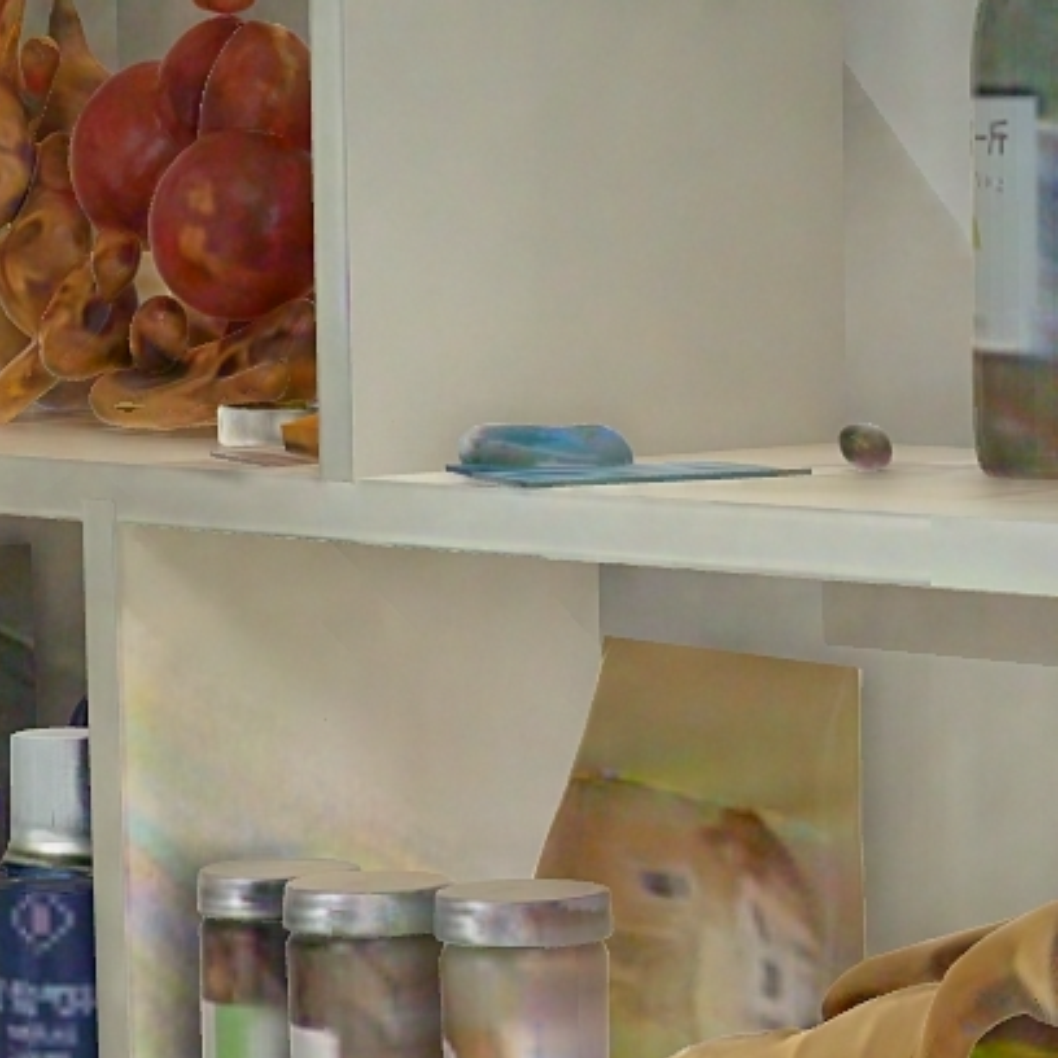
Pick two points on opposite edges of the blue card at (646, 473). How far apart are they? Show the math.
Actual span: about 10.4 cm
Edge pixels: (464, 476), (811, 472)
Apparent span = sqrt((811 - 464)^2 + (476 - 472)^2) = 347 px
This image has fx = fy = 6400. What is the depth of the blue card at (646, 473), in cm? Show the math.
Distance from the camera = focal length * actual span / apparent span = 6400 * 10.4 / 347 = 191.8 cm
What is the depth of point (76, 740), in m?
2.100
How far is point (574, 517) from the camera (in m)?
1.873
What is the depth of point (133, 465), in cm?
205.5
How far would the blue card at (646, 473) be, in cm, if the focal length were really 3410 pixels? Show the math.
Distance from the camera = focal length * actual span / apparent span = 3410 * 10.4 / 347 = 102.2 cm
